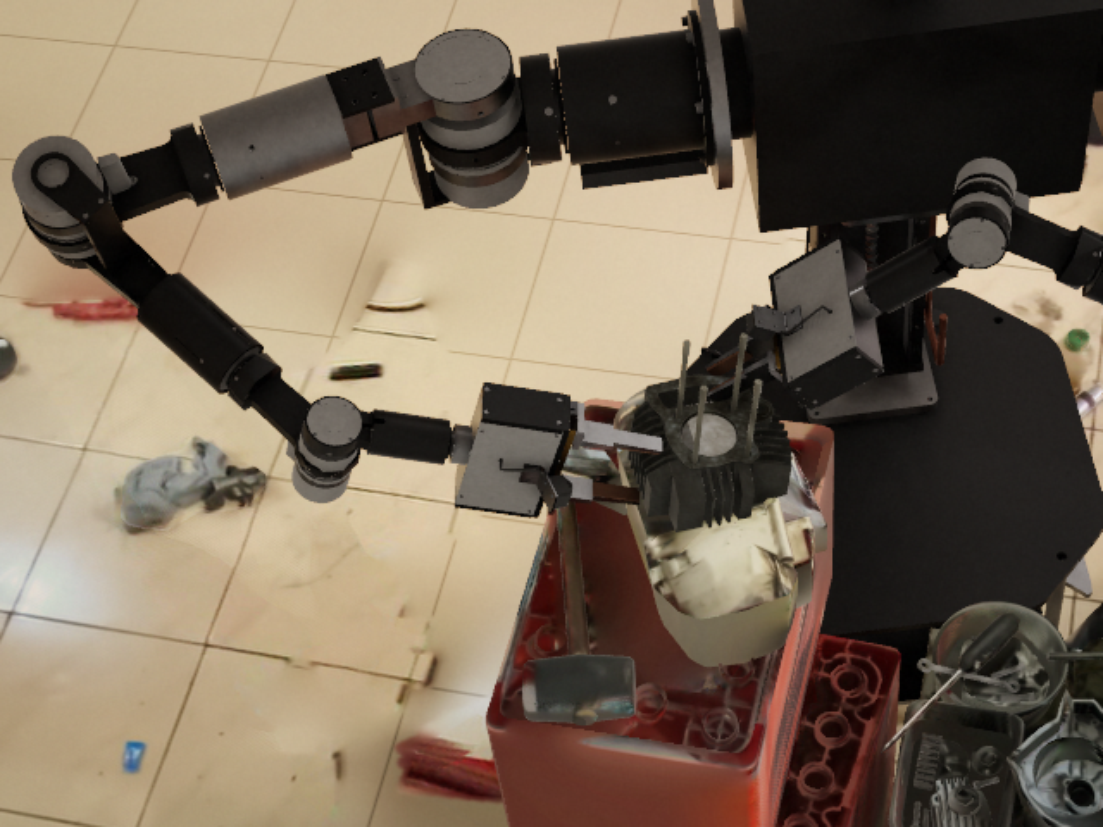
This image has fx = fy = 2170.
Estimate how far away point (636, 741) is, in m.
2.070
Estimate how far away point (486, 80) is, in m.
2.092
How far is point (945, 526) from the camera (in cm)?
273.2
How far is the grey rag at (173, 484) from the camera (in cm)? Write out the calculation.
Actual size ≈ 19.8 cm
Edges: (122, 498), (249, 464)
Size in pixels = √((249 - 122)² + (498 - 464)²) = 131 px
Depth = focal length · actual size / size in pixels = 2170 · 19.8 / 131 = 328.0 cm
